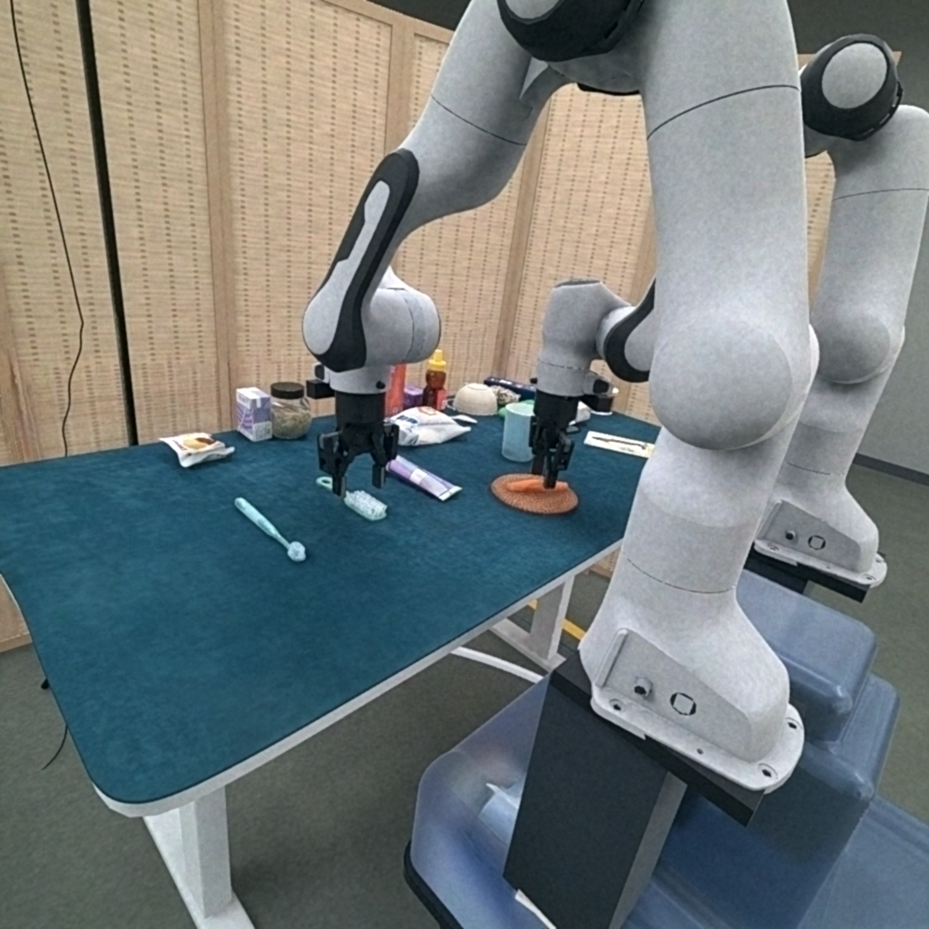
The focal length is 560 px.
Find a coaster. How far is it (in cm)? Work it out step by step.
Location: (542, 501)
Endpoints: (491, 487), (577, 501)
Span in pixels = √((577 − 491)² + (501 − 487)²) = 87 px
Physical span ≈ 15.5 cm
Distance from the camera = focal length × physical span ÷ span in pixels = 560 × 15.5 ÷ 87 = 99.8 cm
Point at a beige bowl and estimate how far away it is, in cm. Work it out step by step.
Location: (473, 393)
Endpoints: (456, 395), (496, 401)
Span in pixels = √((496 − 456)² + (401 − 395)²) = 40 px
Physical span ≈ 10.3 cm
Distance from the camera = focal length × physical span ÷ span in pixels = 560 × 10.3 ÷ 40 = 144.2 cm
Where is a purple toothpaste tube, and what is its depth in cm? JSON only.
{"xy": [411, 469], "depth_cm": 98.3}
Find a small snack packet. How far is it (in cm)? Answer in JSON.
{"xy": [208, 450], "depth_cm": 95.2}
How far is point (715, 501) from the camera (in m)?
0.477
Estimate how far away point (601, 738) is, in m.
0.573
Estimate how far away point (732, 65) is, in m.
0.385
